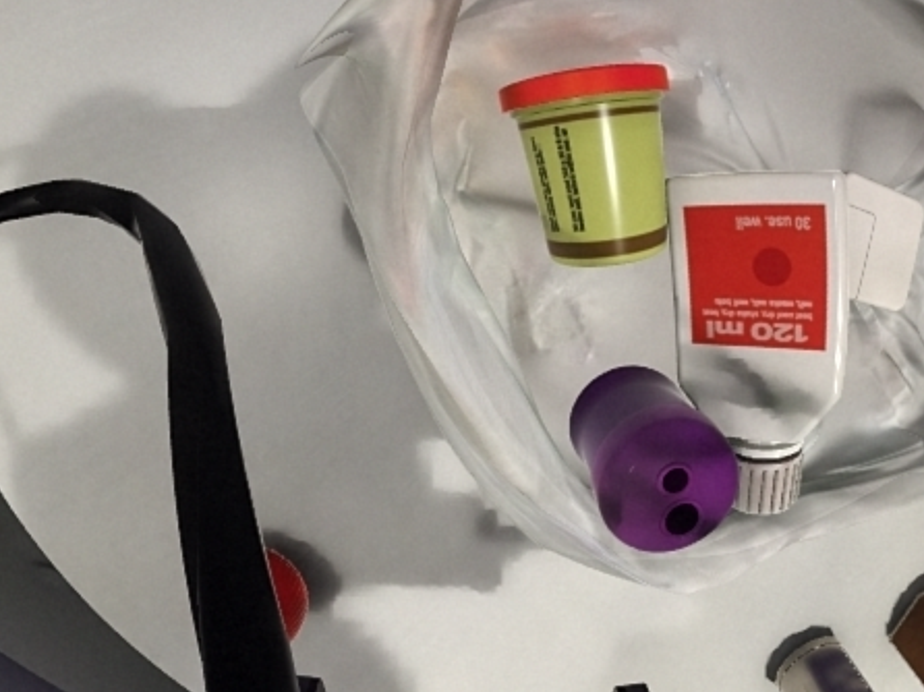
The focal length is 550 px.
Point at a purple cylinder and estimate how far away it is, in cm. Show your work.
Location: (603, 396)
Edges: (569, 438), (667, 377)
Apparent span = sqrt((667 - 569)^2 + (438 - 377)^2) = 115 px
True span: about 4.2 cm
Depth = focal length * true span / apparent span = 550 * 4.2 / 115 = 20.1 cm
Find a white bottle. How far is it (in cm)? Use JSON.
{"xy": [784, 231], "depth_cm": 13.4}
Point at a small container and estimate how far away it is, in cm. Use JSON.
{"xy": [840, 690], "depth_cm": 21.4}
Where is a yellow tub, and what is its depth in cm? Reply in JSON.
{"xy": [601, 183], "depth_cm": 13.6}
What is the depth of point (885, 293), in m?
0.158
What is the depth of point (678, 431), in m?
0.143
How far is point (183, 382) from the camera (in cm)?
3.9
